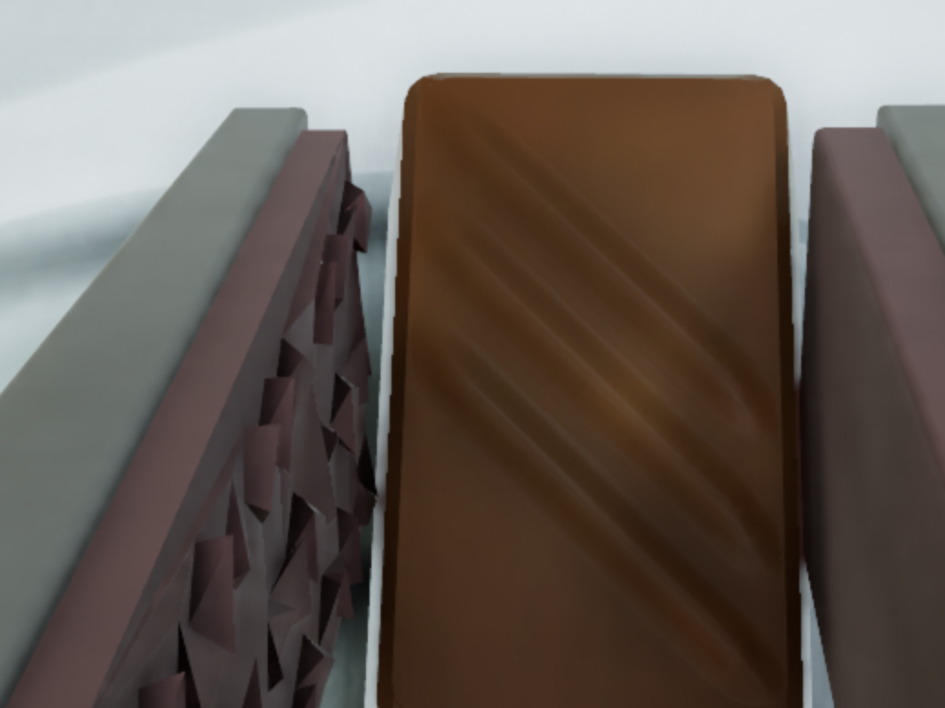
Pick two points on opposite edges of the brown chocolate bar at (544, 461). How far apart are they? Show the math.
Physical size: about 1.9 cm
Endpoints: (377, 459), (801, 466)
Size in pixels = sqrt((801 - 377)^2 + (466 - 459)^2) = 424 px
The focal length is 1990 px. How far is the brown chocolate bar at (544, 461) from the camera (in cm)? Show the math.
Depth = focal length * physical size / size in pixels = 1990 * 1.9 / 424 = 8.9 cm
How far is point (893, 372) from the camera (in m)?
0.07
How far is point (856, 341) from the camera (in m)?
0.07
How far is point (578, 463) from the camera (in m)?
0.09
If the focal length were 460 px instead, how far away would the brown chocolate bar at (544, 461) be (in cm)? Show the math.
Depth = focal length * physical size / size in pixels = 460 * 1.9 / 424 = 2.1 cm
